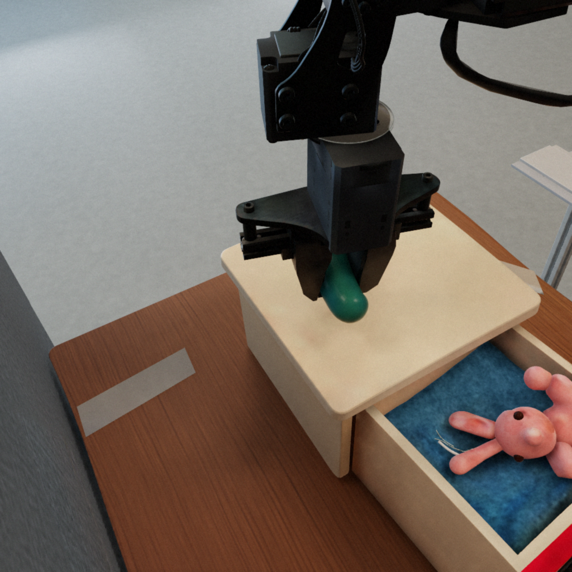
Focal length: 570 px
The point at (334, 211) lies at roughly 23.7 centimetres from the camera.
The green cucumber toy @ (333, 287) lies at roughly 30.1 centimetres from the camera.
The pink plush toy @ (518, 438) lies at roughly 30.4 centimetres from the camera.
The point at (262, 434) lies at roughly 40.5 centimetres from the camera.
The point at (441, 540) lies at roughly 31.2 centimetres from the camera.
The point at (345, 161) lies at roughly 22.2 centimetres from the camera.
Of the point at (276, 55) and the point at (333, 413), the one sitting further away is the point at (333, 413).
